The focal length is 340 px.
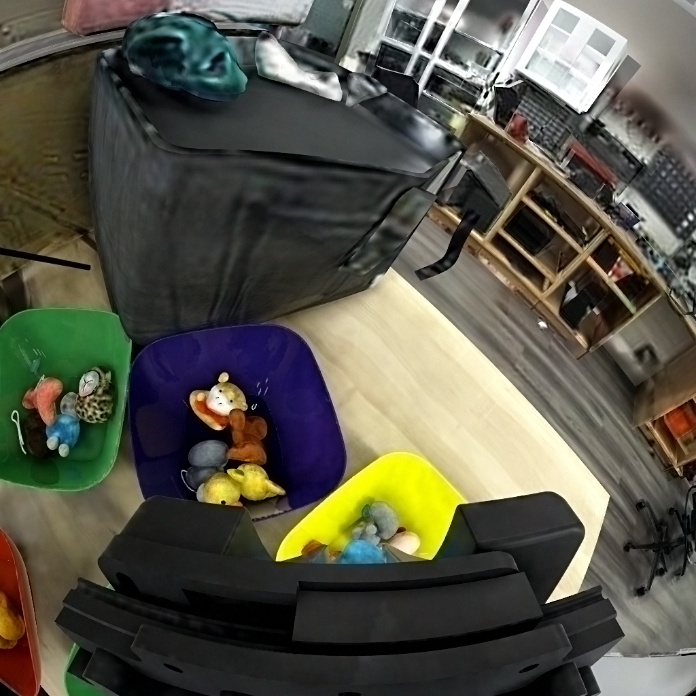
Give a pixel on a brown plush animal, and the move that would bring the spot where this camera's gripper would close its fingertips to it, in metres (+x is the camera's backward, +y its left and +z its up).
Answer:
(244,433), offset (-0.203, 0.114, 0.004)

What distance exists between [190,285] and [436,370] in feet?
1.25

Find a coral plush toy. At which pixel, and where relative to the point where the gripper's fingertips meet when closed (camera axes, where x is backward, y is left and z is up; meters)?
[45,405], offset (-0.114, 0.321, 0.035)

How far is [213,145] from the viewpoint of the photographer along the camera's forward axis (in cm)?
22.1

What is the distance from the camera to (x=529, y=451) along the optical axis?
483 millimetres

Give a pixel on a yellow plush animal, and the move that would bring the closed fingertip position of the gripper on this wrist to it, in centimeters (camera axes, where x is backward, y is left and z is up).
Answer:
(251, 485), offset (-15.5, 9.4, -3.5)

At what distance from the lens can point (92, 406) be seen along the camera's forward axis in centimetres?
28.7

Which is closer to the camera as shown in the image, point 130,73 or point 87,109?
point 130,73

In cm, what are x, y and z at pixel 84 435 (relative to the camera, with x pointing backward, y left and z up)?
(-29.6, 30.0, -9.9)

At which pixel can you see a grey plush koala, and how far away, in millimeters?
(387, 527), 314 millimeters

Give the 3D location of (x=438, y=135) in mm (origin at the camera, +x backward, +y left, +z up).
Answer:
(-373, -119, 278)

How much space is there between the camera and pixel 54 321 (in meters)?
0.29

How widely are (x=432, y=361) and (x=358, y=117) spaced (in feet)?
1.23

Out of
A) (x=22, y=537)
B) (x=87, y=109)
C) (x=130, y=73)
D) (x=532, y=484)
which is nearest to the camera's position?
(x=22, y=537)

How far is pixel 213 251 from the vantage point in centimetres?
21.7

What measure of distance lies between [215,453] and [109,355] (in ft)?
0.57

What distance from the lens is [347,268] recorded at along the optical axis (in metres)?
0.34

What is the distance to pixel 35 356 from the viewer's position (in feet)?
0.95

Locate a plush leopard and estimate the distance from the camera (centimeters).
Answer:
[98, 399], 29.3 centimeters

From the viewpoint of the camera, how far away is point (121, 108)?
0.16 meters

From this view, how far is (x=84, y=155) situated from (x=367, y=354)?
528mm

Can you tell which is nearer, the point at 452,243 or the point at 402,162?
the point at 402,162
